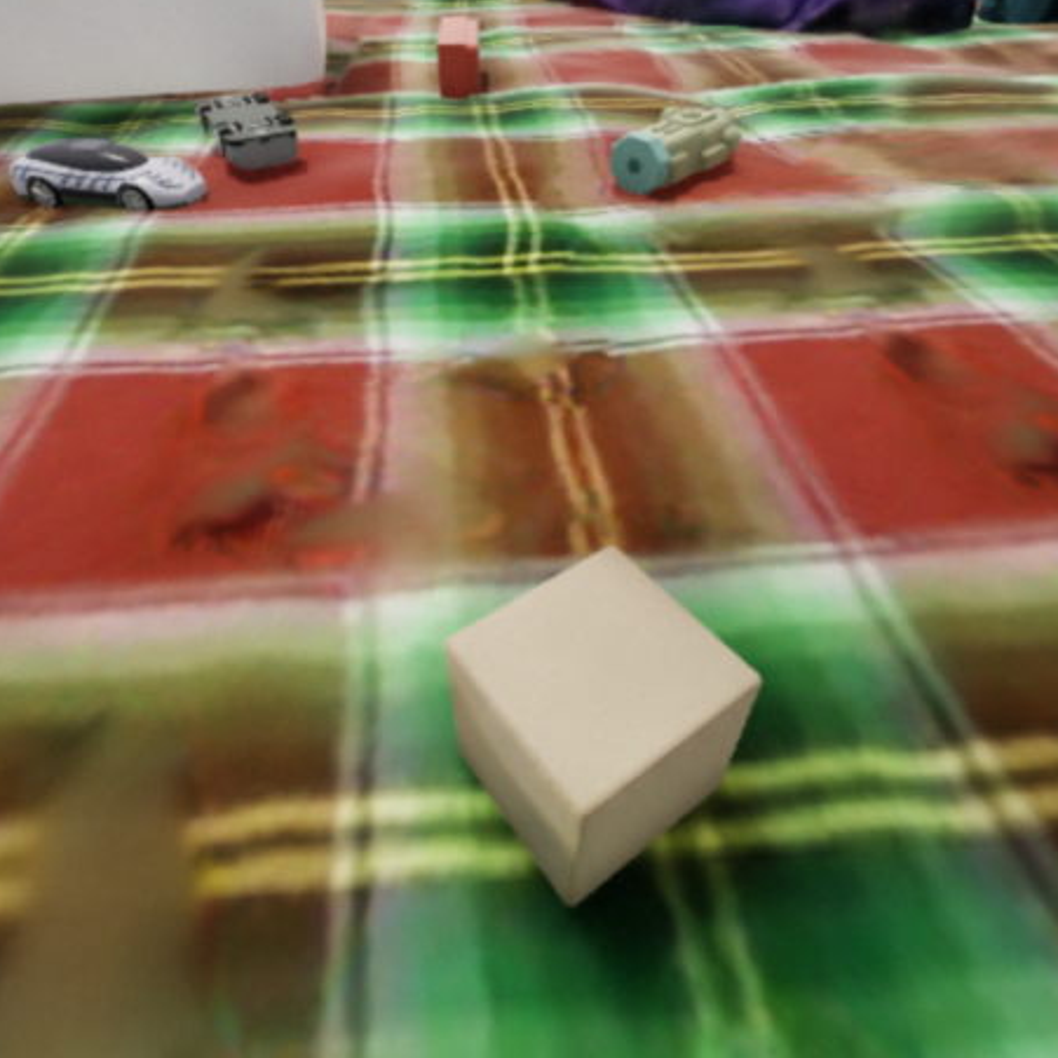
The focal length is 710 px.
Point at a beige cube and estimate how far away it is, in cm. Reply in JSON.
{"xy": [559, 679], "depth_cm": 7.7}
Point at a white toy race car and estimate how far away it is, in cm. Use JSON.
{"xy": [87, 160], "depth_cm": 23.3}
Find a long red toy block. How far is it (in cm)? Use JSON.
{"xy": [458, 55], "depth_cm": 32.5}
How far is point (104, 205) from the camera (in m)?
0.238
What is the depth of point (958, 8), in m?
0.427
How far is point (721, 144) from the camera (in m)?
0.258
